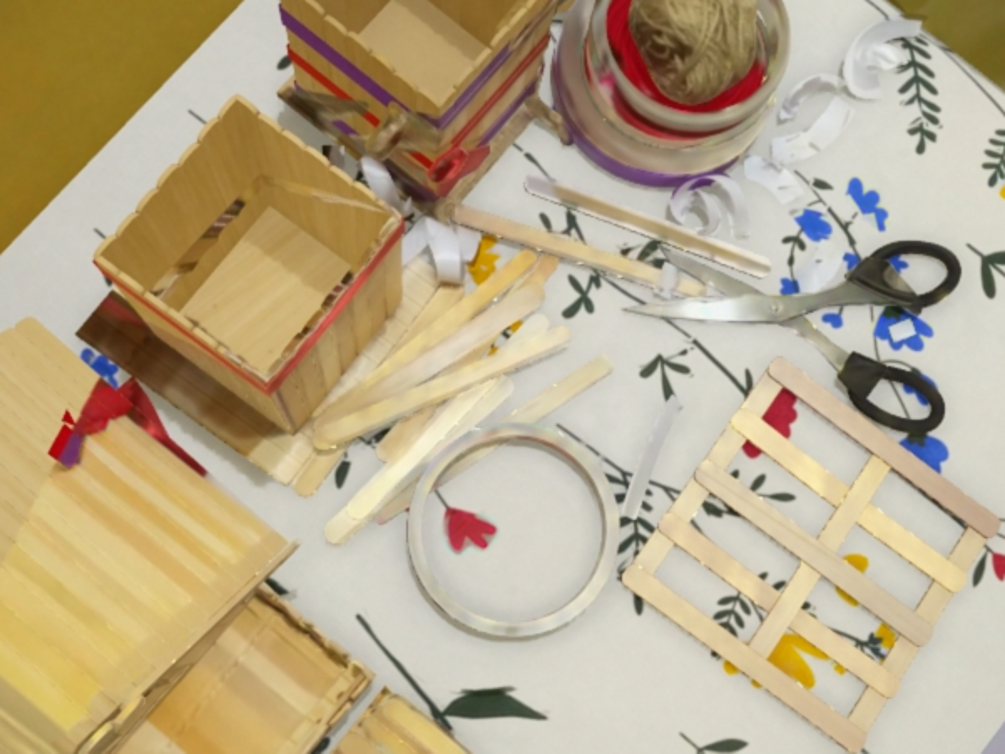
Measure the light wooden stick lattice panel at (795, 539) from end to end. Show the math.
True size ≈ 11.4 cm
Edges: (697, 466), (929, 639)
Apparent size = √((929 - 697)² + (639 - 466)²) = 289 px
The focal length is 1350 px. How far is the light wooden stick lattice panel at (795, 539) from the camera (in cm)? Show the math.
Depth = focal length × true size / apparent size = 1350 × 11.4 / 289 = 53.3 cm
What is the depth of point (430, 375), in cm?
52.9
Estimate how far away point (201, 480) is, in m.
0.439
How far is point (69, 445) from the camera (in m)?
0.422
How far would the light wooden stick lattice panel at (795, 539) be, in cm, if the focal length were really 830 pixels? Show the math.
Depth = focal length × true size / apparent size = 830 × 11.4 / 289 = 32.7 cm
